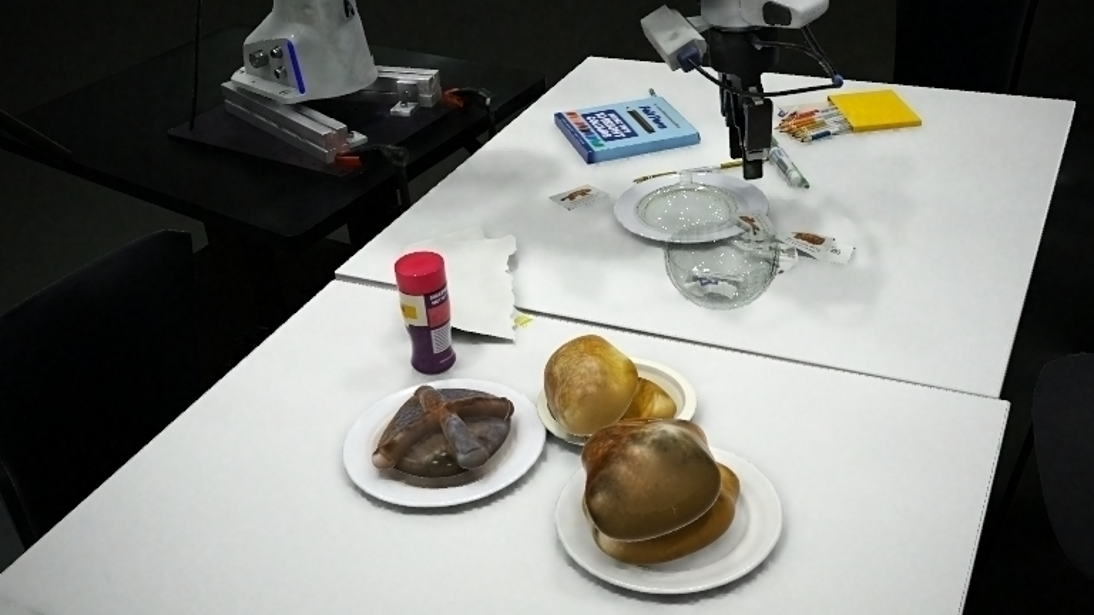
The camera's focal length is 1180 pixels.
[INFO] the white plate seen at (732, 563) observed depth: 93.6 cm
[INFO] the dark brown bread seen at (452, 417) breadth: 11.0 cm
[INFO] the dark brown bread seen at (452, 417) depth estimate: 106.0 cm
[INFO] width across the glass bowl seen at (694, 244): 12.0 cm
[INFO] width across the brown bread roll seen at (643, 481): 10.7 cm
